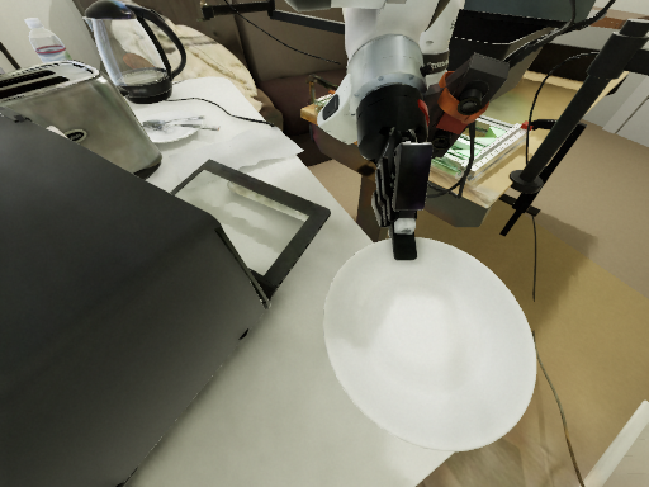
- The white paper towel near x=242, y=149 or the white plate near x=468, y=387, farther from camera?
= white paper towel
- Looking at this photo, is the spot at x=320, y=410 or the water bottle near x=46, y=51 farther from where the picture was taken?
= water bottle near x=46, y=51
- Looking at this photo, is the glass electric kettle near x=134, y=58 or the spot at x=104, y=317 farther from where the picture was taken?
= glass electric kettle near x=134, y=58
